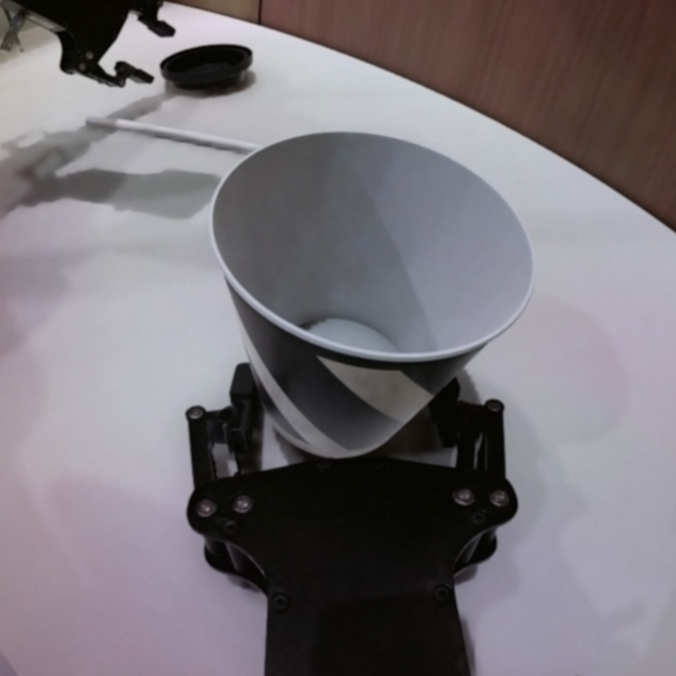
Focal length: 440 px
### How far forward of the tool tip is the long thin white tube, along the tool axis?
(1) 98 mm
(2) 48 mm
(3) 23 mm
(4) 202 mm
(4)

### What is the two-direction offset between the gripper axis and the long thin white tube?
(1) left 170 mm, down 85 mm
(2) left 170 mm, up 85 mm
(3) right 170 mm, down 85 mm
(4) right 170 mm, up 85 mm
(2)

